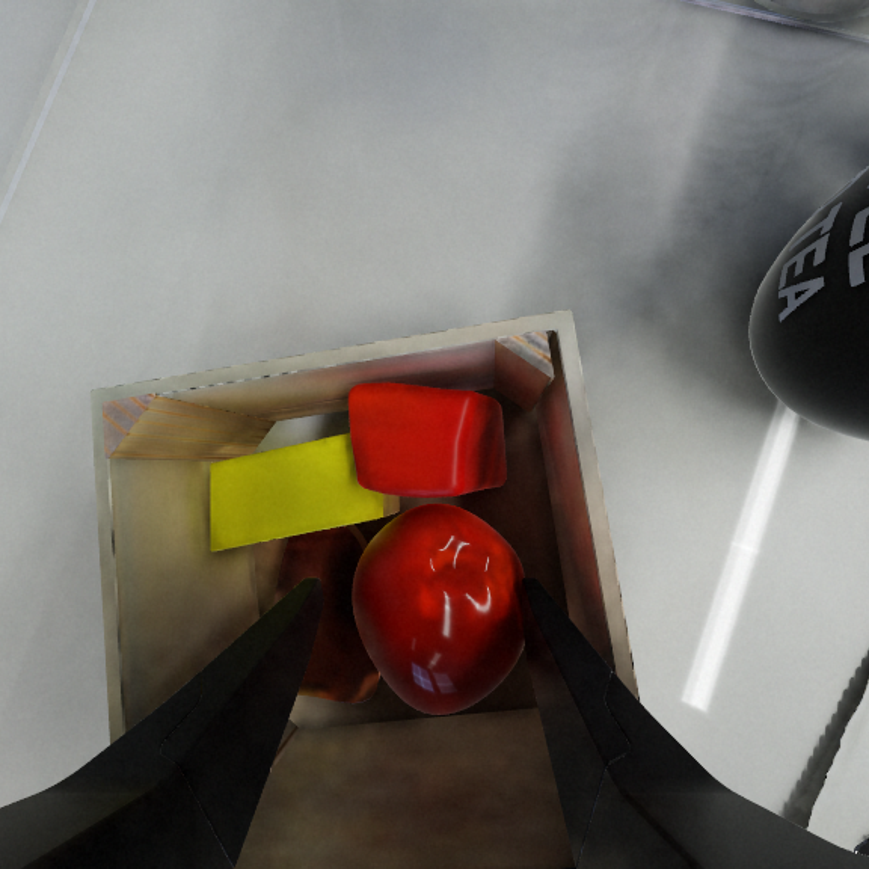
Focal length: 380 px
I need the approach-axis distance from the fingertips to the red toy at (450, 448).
1.7 centimeters

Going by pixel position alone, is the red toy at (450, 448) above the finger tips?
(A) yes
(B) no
A

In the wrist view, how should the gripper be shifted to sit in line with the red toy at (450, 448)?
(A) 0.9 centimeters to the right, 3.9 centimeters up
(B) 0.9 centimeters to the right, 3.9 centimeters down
A

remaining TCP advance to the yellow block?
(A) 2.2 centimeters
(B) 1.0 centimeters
A

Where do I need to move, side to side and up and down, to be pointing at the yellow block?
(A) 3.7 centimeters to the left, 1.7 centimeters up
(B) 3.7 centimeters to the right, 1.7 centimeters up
A

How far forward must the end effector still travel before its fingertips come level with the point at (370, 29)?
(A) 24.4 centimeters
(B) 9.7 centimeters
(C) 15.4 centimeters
C

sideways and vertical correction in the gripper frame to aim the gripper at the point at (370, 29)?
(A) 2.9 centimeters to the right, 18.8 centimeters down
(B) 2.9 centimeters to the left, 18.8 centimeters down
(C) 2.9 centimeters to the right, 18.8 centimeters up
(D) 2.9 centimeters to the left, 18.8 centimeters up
D

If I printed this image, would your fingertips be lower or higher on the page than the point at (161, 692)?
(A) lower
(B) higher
B

